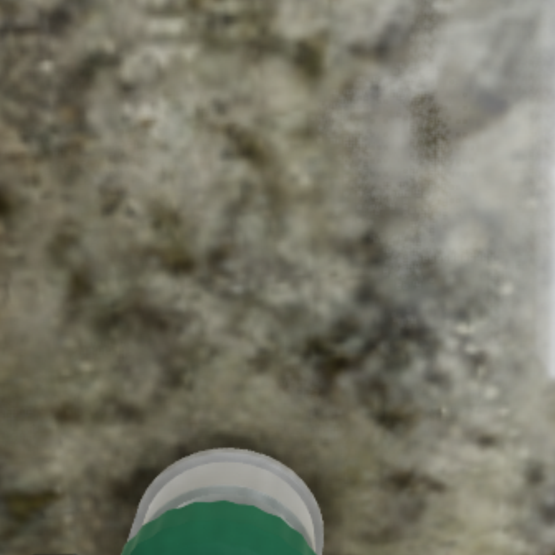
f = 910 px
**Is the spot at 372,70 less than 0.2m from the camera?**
Yes.

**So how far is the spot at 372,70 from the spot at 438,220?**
About 0.024m.

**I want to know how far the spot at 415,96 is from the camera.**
About 0.130m.

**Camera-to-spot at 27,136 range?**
About 0.133m.

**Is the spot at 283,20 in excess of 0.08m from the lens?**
Yes.

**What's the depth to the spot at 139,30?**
About 0.128m.

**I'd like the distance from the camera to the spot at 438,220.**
About 0.135m.

